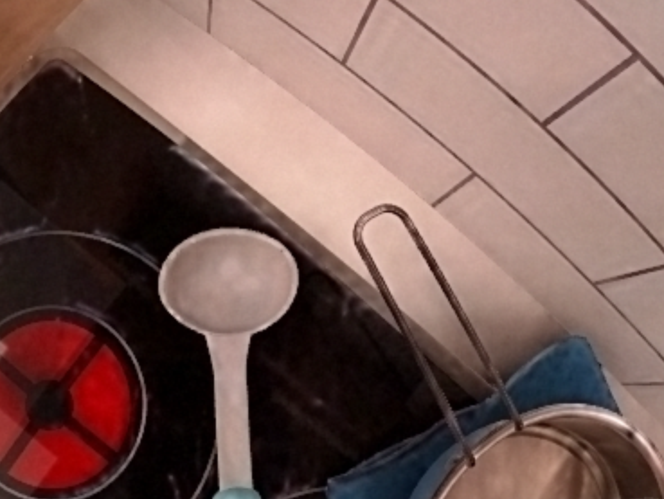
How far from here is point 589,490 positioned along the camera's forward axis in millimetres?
189

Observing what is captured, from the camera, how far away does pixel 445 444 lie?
0.182 m

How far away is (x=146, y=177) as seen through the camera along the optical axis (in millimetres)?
187

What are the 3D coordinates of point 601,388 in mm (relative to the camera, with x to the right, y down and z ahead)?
(97, 46, 200)

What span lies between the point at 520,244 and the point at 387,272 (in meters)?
0.044

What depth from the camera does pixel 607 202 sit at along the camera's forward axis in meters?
0.144

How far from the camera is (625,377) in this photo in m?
0.207

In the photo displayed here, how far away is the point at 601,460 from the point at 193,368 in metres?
0.140

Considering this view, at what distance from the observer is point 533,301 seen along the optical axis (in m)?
0.211

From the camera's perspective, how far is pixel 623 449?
0.568 feet

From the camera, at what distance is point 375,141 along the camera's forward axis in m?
0.199

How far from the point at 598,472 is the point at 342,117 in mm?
149

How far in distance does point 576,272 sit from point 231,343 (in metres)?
0.107

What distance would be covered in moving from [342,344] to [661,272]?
3.83 inches

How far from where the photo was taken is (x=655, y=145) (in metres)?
0.118

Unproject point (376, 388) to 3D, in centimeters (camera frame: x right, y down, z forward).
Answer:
(1.4, 4.3, 18.8)

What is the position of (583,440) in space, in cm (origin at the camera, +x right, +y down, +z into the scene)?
(8.6, 6.1, 18.8)
